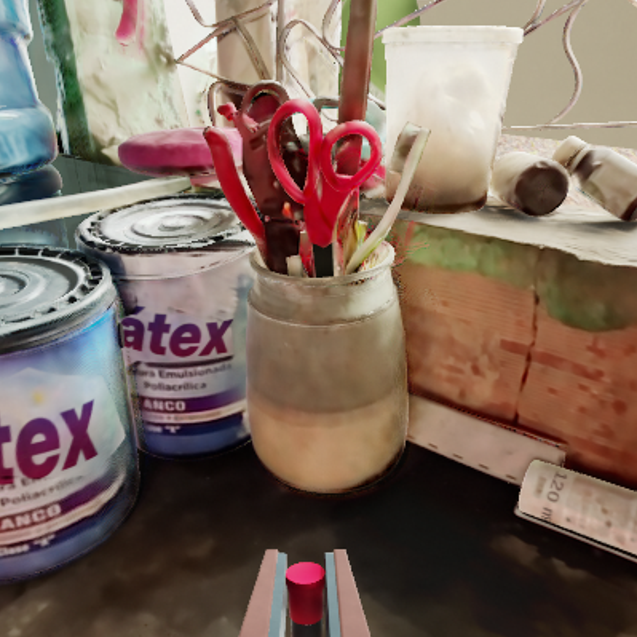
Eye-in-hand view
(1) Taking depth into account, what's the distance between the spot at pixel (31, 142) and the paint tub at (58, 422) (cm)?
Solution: 27.7 centimeters
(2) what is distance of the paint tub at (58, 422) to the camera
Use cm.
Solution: 37.2 centimeters
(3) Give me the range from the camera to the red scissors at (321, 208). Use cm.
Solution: 37.2 centimeters
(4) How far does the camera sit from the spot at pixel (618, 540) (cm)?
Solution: 40.4 centimeters
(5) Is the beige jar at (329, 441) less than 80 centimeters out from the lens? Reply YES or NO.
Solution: YES
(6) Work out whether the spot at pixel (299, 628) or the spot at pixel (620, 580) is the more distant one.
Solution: the spot at pixel (620, 580)
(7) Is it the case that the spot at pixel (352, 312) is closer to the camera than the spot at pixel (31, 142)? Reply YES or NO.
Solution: YES
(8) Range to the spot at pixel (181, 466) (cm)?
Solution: 51.8 centimeters
